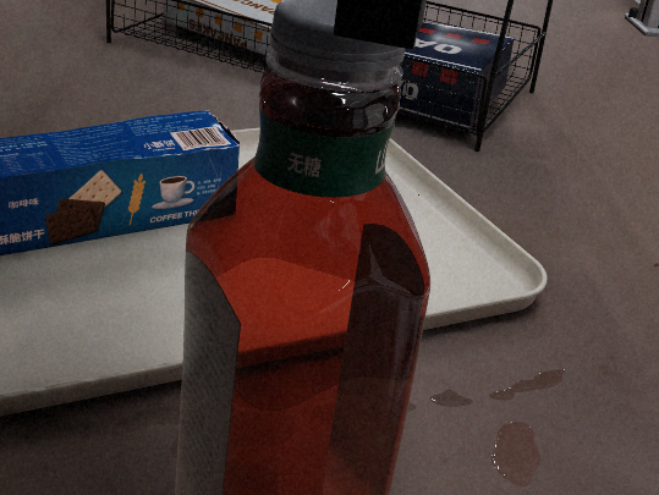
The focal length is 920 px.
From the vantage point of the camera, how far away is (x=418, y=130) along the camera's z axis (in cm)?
81.7

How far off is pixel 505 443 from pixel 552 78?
58.7 centimetres

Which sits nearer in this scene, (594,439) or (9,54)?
(594,439)

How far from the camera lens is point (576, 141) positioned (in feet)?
2.752

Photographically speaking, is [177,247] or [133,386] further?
[177,247]

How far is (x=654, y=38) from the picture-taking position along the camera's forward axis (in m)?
1.147

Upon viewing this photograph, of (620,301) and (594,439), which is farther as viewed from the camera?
(620,301)

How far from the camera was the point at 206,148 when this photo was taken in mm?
593

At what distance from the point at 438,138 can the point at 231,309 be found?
551 millimetres

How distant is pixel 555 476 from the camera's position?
469 mm

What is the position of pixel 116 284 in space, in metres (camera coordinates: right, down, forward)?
(-0.128, 0.022, 0.551)

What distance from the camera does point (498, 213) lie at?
69.9cm

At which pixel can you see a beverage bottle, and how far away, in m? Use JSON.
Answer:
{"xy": [303, 480], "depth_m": 0.308}

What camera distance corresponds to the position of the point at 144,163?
57.4 cm

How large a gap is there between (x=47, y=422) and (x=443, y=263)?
0.281 m

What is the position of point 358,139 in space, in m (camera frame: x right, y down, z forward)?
(0.008, -0.031, 0.267)

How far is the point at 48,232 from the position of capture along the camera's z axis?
567mm

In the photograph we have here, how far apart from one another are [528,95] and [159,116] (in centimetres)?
44.4
